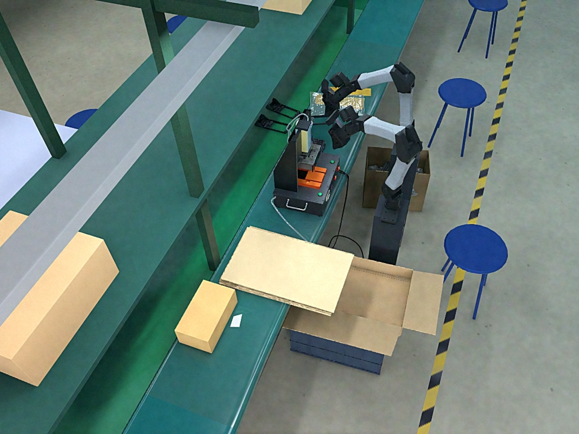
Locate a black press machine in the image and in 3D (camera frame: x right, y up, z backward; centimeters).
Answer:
(293, 172), at (1.9, 19.5, -228.1)

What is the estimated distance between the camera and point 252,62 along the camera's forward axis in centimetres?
243.9

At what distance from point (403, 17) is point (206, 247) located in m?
2.327

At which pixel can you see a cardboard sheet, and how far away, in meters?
(286, 264), 2.198 meters

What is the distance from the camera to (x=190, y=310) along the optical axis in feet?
6.572

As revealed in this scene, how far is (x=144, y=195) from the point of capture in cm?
190.8

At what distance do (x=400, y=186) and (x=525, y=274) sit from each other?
1.222 meters

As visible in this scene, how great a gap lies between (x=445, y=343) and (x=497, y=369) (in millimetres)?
279

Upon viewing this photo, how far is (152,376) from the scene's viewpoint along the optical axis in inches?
76.72

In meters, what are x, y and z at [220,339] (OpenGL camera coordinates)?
(-0.266, -0.473, -2.026)

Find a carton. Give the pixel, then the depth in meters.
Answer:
(201, 317), 1.982 meters

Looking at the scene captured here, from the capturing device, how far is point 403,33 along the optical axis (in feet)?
11.173

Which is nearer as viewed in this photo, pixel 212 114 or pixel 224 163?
pixel 224 163

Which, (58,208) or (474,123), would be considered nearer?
(58,208)

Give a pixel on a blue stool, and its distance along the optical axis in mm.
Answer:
[483,253], 2614 mm

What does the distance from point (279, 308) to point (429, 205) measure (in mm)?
1682

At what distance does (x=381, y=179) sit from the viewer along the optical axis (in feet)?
10.503

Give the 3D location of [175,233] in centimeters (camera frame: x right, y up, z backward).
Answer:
(-39.0, -5.6, -178.7)

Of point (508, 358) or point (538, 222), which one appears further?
point (538, 222)

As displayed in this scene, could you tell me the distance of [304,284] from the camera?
83.87 inches

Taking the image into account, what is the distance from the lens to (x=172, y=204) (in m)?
1.876
